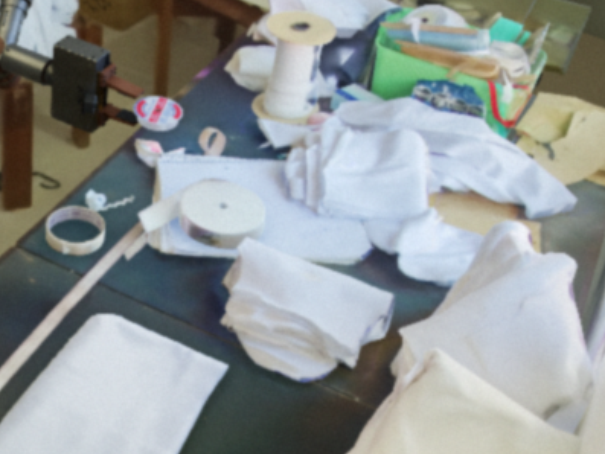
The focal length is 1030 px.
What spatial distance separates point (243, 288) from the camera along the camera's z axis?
1313mm

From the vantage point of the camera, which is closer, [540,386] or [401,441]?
[401,441]

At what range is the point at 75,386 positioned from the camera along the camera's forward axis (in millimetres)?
1196

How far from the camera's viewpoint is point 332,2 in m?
1.806

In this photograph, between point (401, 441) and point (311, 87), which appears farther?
point (311, 87)

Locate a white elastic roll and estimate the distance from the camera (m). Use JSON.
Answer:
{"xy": [240, 215], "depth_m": 1.449}

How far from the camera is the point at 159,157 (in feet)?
5.104

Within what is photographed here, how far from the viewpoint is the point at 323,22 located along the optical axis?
167.4cm

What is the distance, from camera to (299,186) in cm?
154.8

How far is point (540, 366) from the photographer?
1.192 m

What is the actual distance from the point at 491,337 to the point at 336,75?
2.441ft

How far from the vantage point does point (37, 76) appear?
1.686 meters

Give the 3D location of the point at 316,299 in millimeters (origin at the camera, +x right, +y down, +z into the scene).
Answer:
(17, 91, 1315)

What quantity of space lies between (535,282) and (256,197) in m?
0.446

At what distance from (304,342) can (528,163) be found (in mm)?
561

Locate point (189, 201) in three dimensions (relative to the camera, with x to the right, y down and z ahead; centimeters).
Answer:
(-16.0, -3.6, 145.2)

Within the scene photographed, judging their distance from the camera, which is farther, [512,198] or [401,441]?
[512,198]

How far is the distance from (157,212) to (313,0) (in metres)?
0.573
